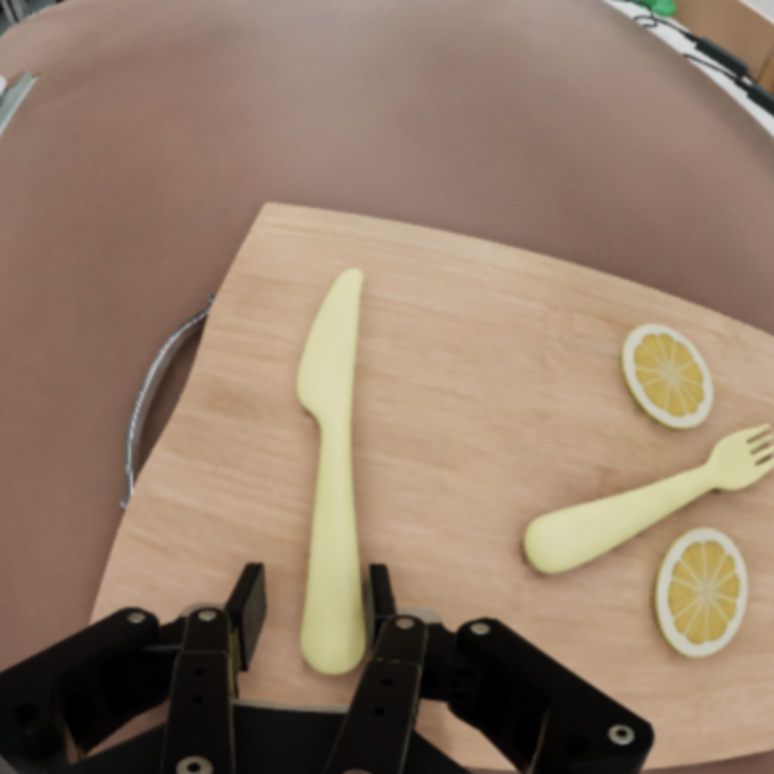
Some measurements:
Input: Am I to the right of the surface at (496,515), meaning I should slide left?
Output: No
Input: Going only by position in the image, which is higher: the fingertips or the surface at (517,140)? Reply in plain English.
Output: In the image, the surface at (517,140) appears higher than the fingertips.
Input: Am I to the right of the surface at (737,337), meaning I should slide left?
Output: No
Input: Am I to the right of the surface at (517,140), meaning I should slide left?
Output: No
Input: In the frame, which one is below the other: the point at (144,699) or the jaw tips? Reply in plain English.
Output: The point at (144,699) appears below the jaw tips in the frame.
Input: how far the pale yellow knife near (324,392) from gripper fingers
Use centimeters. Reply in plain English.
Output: From the fingertips, the distance to the pale yellow knife near (324,392) comes to 7.6 cm.
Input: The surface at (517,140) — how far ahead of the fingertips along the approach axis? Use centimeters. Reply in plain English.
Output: Along the gripper's pointing direction, the surface at (517,140) lies ahead of the fingertips by 15.5 cm.
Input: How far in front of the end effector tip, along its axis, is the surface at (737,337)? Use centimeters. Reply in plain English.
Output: Looking down the gripper's axis, the fingertips are behind the surface at (737,337) by 5.3 cm.
